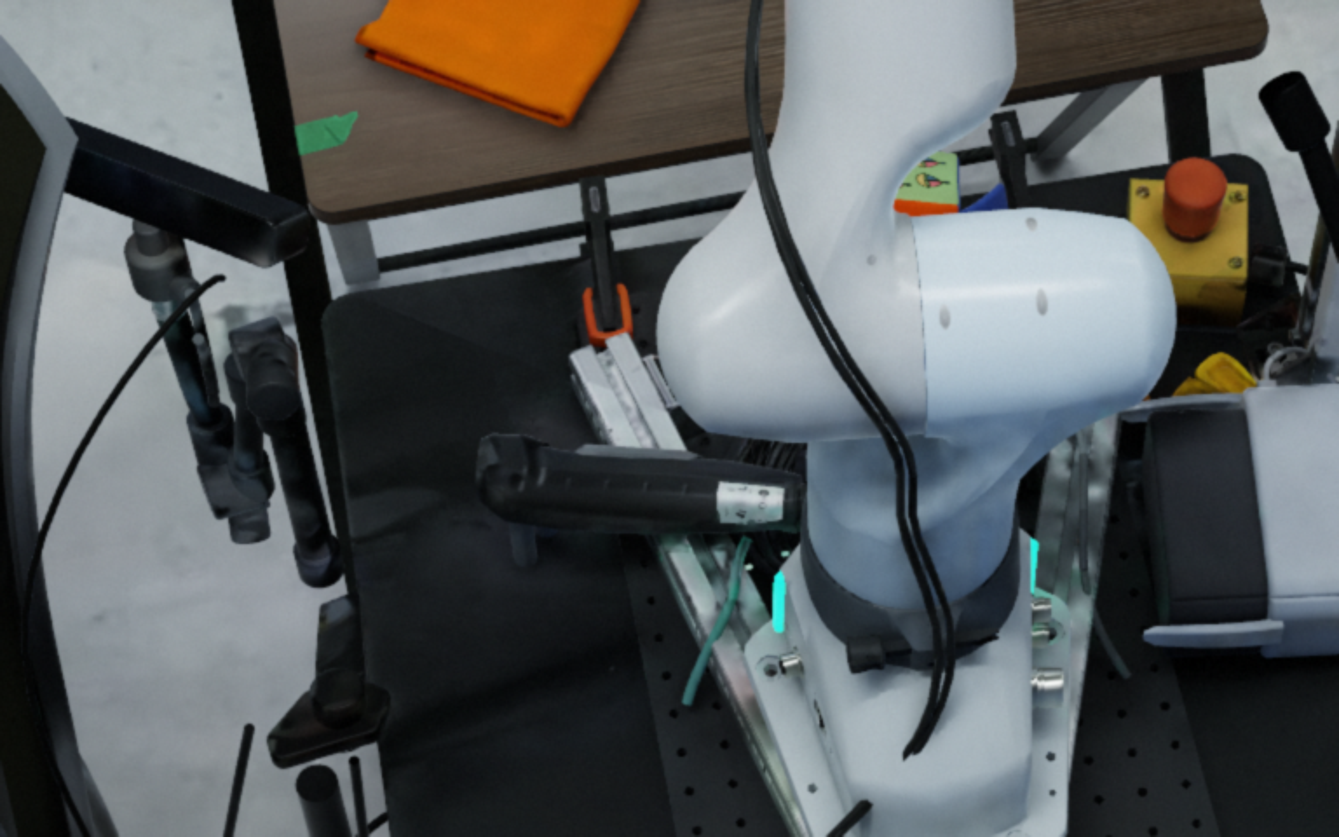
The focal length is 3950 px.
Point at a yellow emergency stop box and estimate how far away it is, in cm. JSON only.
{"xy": [1210, 278], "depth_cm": 237.7}
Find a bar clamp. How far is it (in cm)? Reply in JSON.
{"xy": [607, 311], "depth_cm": 241.2}
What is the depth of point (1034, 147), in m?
3.31
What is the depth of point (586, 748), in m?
2.29
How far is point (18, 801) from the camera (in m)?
2.23
